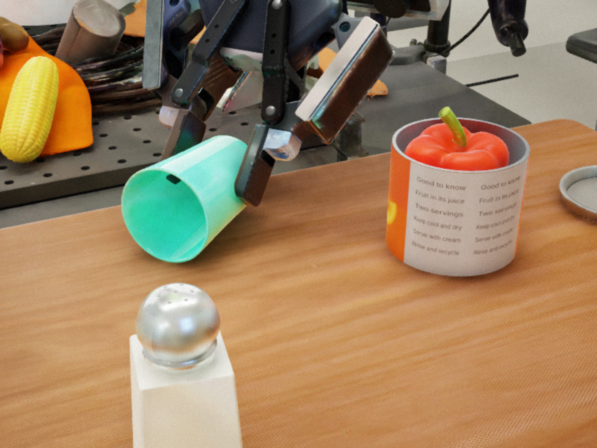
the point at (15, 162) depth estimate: 62.2 cm
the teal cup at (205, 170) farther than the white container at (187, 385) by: 15.9 cm
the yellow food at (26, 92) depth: 61.6 cm
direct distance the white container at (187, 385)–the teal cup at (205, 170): 17.5 cm
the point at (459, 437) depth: 33.1 cm
